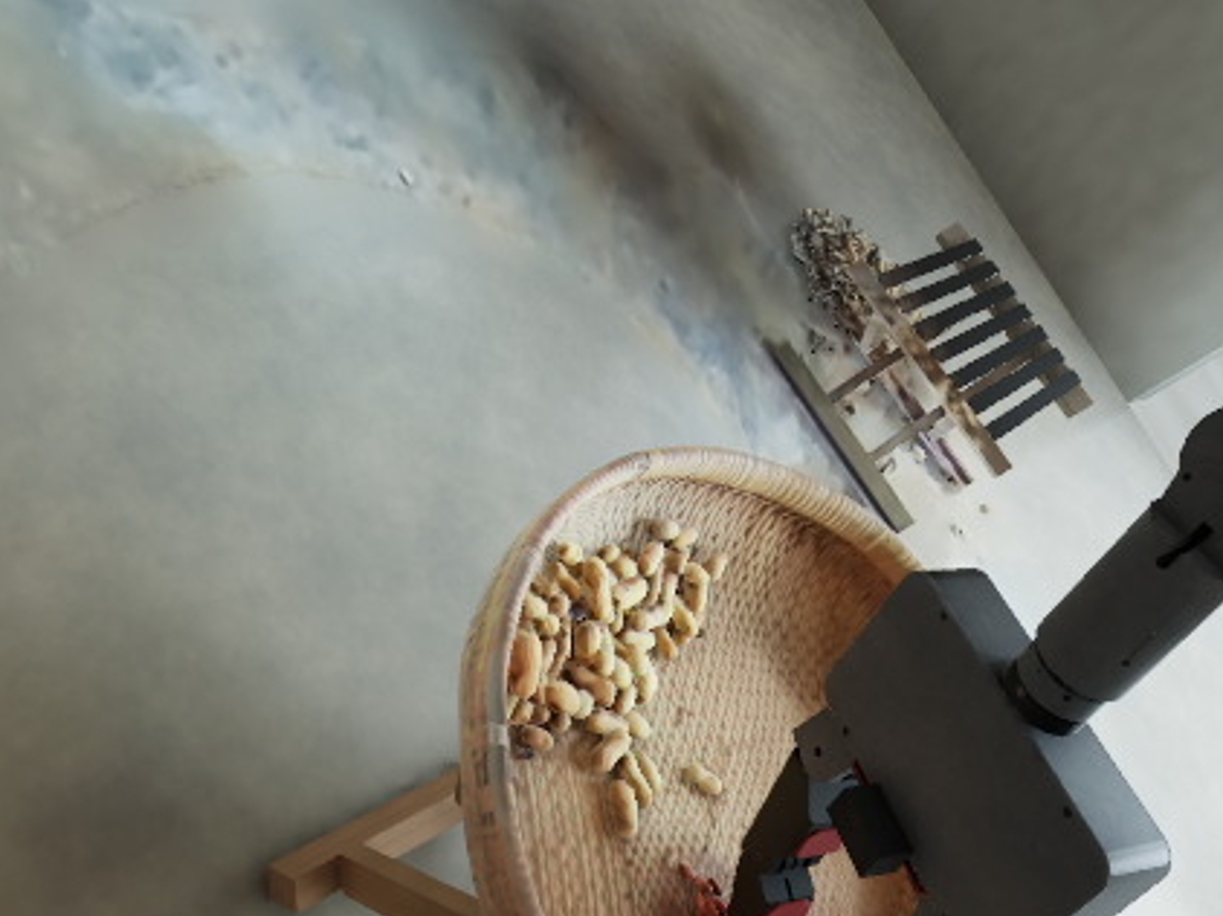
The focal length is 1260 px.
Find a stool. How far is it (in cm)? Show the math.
Position in the image: (896, 517)
Opposite edges: (846, 269), (999, 476)
Size in the image = √((999 − 846)² + (476 − 269)²) = 257 px
True size ≈ 33.3 cm
Depth = focal length × true size / size in the image = 1260 × 33.3 / 257 = 163.3 cm
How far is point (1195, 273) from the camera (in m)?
2.36
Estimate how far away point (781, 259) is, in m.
2.01
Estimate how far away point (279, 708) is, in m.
1.11
